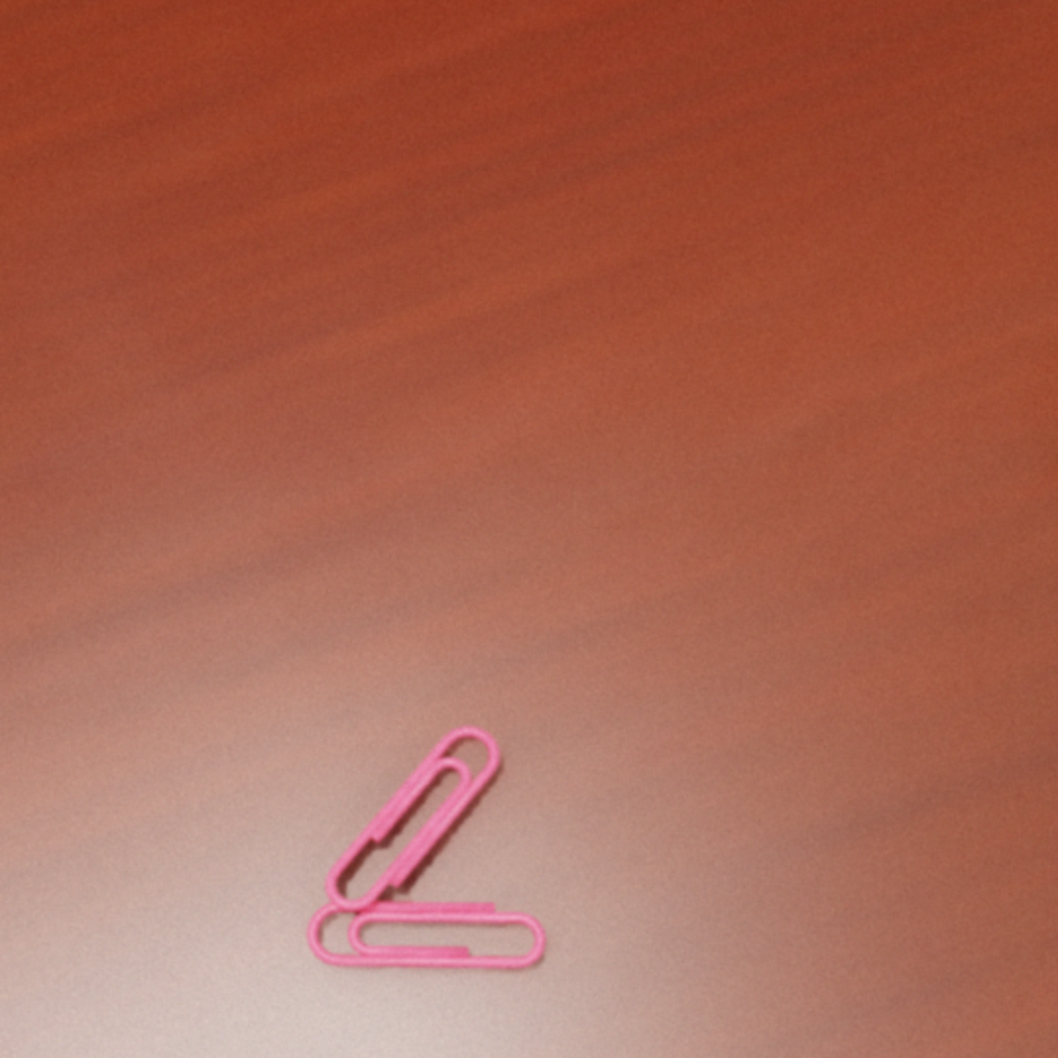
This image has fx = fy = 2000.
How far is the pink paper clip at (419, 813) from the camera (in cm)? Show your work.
True span ≈ 2.8 cm
Edge pixels: (338, 908), (488, 733)
Span in pixels = √((488 − 338)² + (908 − 733)²) = 230 px
Distance = focal length × true span ÷ span in pixels = 2000 × 2.8 ÷ 230 = 24.3 cm
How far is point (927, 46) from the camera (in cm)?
27.1
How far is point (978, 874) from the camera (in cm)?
23.8
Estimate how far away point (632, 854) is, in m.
0.24
